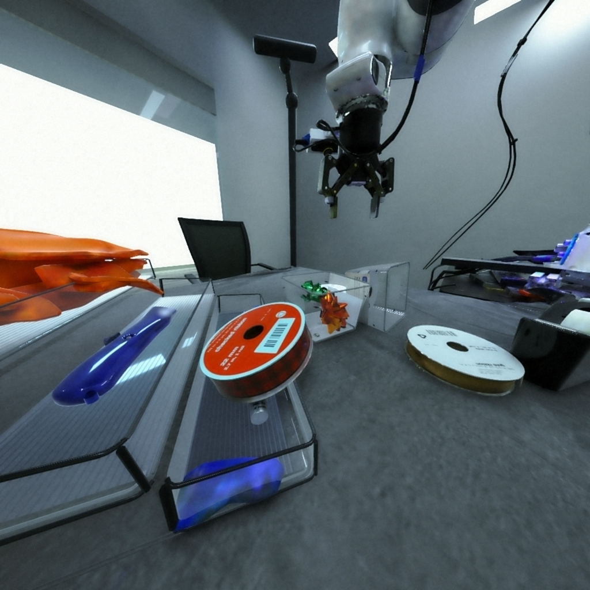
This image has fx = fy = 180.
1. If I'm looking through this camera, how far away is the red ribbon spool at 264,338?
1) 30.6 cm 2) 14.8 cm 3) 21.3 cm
2)
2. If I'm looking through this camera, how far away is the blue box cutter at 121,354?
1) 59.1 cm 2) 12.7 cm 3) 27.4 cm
2)
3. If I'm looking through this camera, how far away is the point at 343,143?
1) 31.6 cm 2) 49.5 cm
1)
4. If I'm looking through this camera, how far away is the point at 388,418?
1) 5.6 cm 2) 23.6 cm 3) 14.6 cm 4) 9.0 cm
3)
